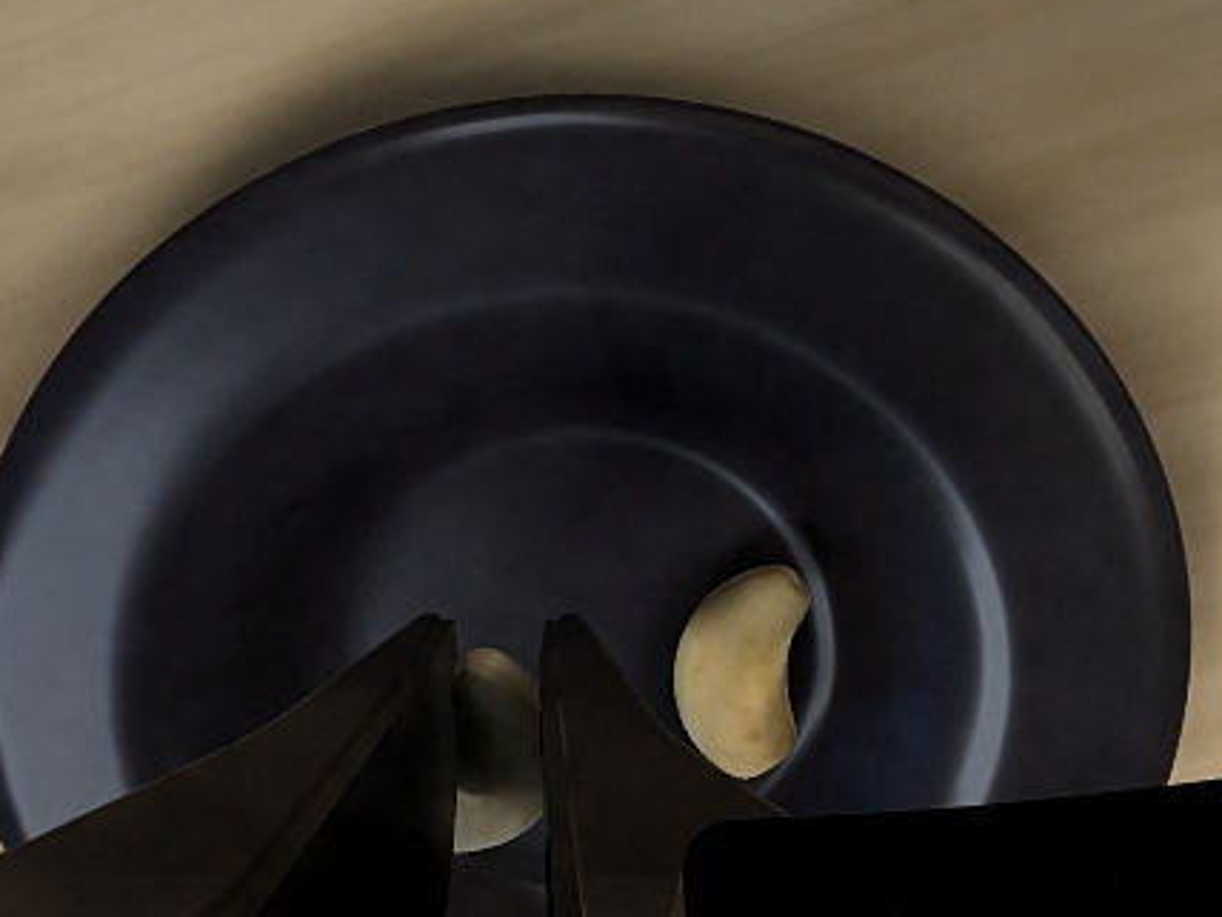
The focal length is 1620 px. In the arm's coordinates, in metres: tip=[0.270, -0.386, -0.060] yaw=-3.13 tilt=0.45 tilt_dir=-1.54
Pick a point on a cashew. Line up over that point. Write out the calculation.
Cashew: at (735, 735)
Spot straight below the gripper: (516, 516)
Gap right in the picture ≈ 0.020 m
Gap up in the picture ≈ -0.018 m
Picture right, in the arm's axes = (cos(yaw), sin(yaw)) = (cos(-3.13), sin(-3.13)) = (-1.000, -0.012)
Picture up, in the arm's axes = (-sin(yaw), cos(yaw)) = (0.012, -1.000)
Move = gap right × picture right + gap up × picture up = 0.020 × (-1.000, -0.012) + (-0.018) × (0.012, -1.000) = (-0.020, 0.018) m
New position = tip + move = (0.270, -0.386) + (-0.020, 0.018) = (0.250, -0.368) m
Length of the move = √((-0.020)² + 0.018²) = 0.027 m
Lined up before the move (within 0.02 m)? 0.027 ≥ 0.02, so no
